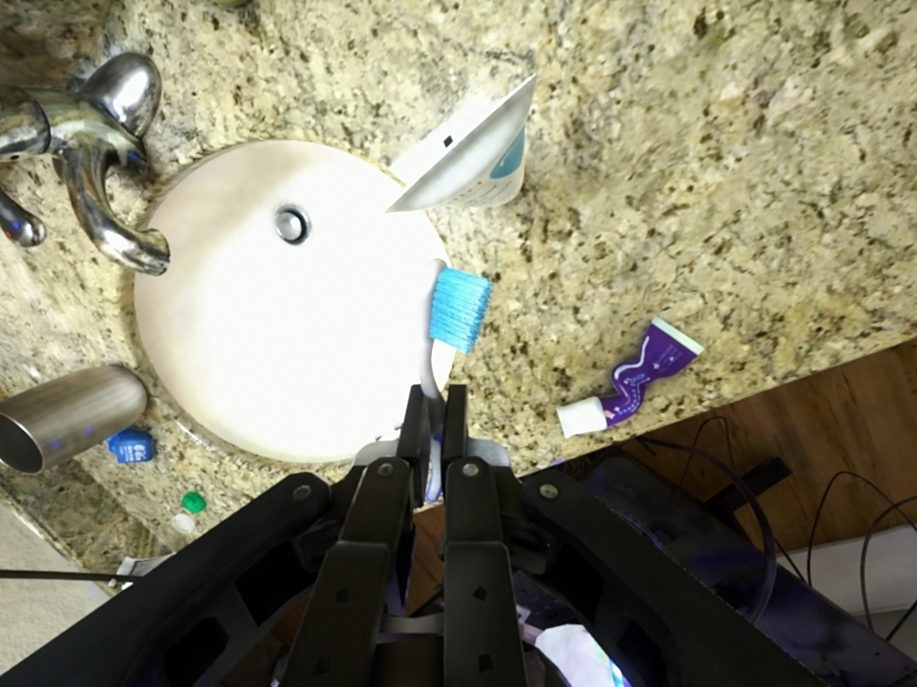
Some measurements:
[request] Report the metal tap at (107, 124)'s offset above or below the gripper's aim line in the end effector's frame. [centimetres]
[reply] 10.9 centimetres up
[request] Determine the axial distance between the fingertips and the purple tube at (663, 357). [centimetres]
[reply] Roughly 15.1 centimetres
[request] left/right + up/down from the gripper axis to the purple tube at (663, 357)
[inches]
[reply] 7.1 inches to the right; 2.6 inches down
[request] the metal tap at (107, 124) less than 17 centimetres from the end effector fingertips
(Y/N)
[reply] N
